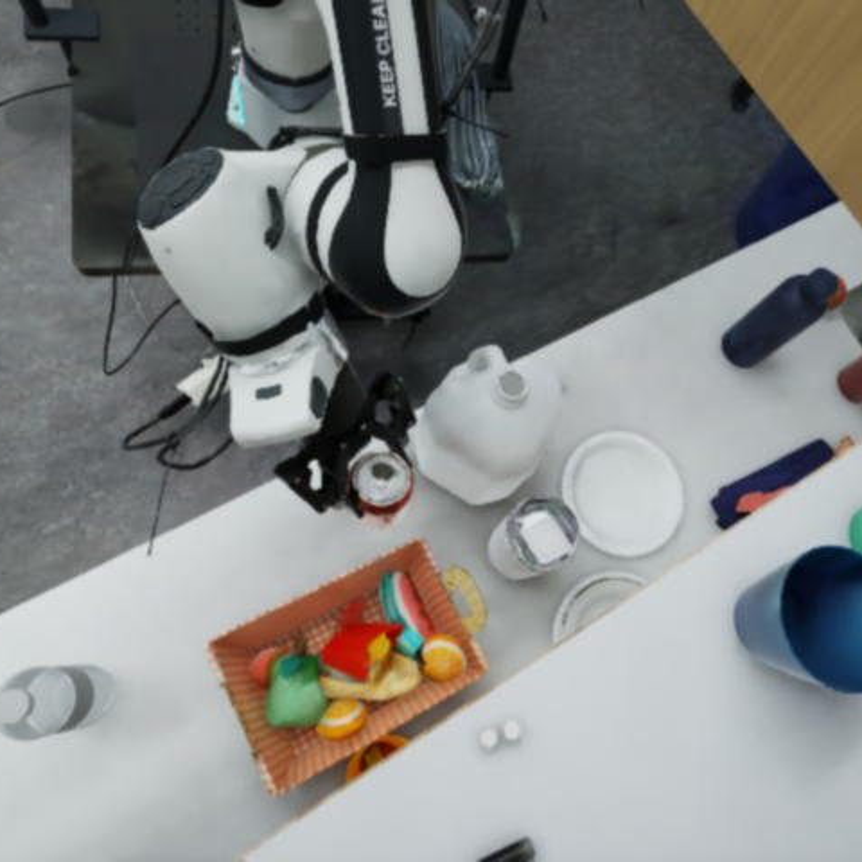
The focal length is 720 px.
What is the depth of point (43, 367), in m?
1.74
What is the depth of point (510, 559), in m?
0.83
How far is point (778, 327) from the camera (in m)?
1.01
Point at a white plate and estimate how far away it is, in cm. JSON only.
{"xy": [642, 498], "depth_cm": 103.5}
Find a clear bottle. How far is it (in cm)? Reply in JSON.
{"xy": [56, 692], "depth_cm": 68.1}
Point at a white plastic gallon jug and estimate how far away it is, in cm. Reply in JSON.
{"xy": [501, 412], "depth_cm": 78.6}
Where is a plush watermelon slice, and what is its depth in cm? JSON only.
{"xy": [408, 607], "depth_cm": 86.4}
